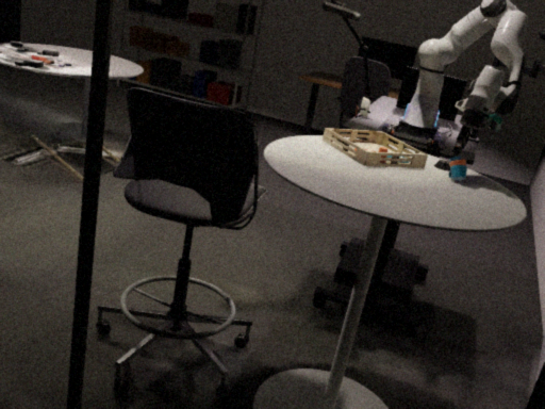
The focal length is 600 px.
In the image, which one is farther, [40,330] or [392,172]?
[40,330]

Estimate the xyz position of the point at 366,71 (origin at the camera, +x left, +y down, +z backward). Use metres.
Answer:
(-0.513, -0.722, -3.294)

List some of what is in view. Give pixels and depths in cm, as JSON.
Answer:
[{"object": "chair", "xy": [169, 140], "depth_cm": 221.5}, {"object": "wooden box", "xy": [360, 158], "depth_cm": 218.1}]

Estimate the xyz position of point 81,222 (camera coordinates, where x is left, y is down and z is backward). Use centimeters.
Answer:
(56.4, 5.2, -178.7)

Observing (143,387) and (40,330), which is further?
(40,330)

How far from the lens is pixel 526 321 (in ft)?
11.91

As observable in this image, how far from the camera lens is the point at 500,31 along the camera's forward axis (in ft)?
7.58

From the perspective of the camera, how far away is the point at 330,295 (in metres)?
3.26

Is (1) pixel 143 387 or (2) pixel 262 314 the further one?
(2) pixel 262 314

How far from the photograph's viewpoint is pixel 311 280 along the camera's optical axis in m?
3.62

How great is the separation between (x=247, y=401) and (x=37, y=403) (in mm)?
815

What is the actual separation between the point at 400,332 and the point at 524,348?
70.6 cm

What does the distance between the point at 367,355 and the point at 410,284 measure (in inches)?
21.47

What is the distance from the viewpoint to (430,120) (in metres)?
2.75

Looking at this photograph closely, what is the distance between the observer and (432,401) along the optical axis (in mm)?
2730

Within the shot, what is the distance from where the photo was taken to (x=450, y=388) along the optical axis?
2848mm

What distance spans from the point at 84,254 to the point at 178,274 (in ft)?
2.49

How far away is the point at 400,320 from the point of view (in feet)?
10.41
